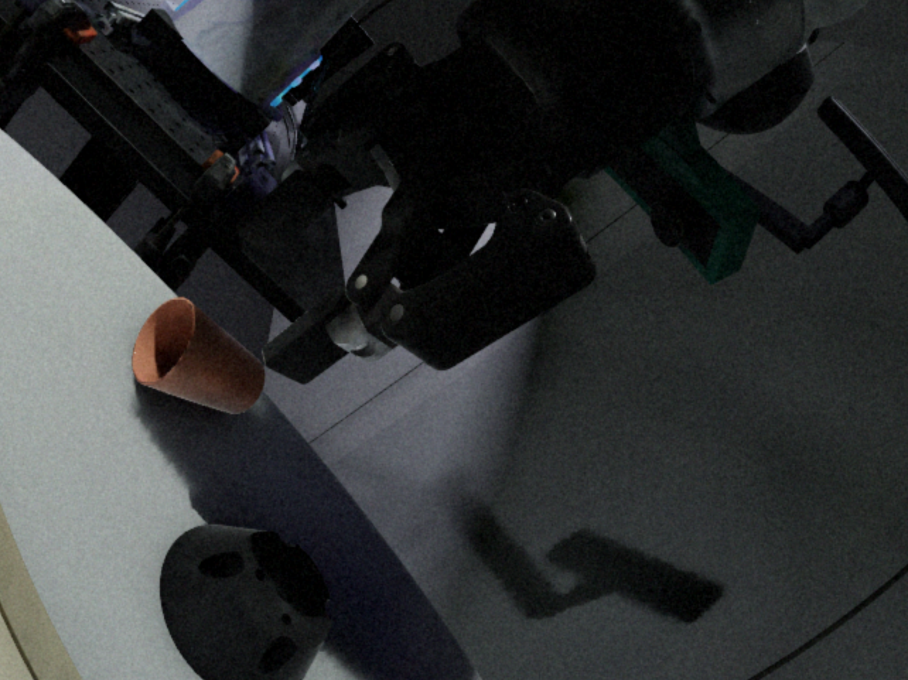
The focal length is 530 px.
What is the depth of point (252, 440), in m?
0.260
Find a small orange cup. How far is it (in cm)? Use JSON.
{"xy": [191, 355], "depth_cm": 20.4}
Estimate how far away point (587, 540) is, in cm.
81.1
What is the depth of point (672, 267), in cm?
113.9
